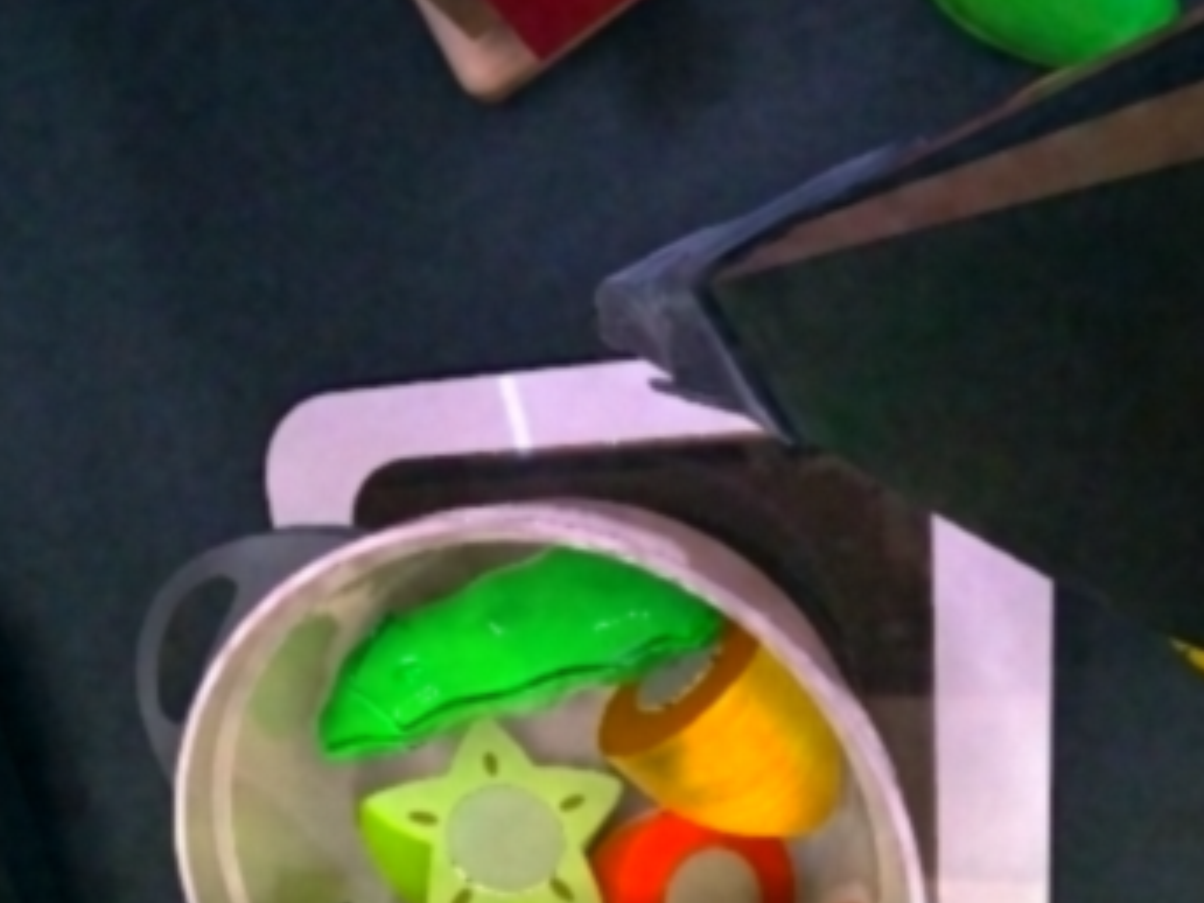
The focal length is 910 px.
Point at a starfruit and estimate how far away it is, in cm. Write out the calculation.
Pixel: (442, 834)
Opposite edges: (375, 855), (590, 843)
Apparent size = √((590 - 375)² + (855 - 843)²) = 215 px
Physical size ≈ 4.2 cm
Distance from the camera = focal length · physical size / apparent size = 910 · 4.2 / 215 = 17.8 cm
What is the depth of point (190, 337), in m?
0.23
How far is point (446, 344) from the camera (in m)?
0.21
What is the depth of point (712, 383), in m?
0.07
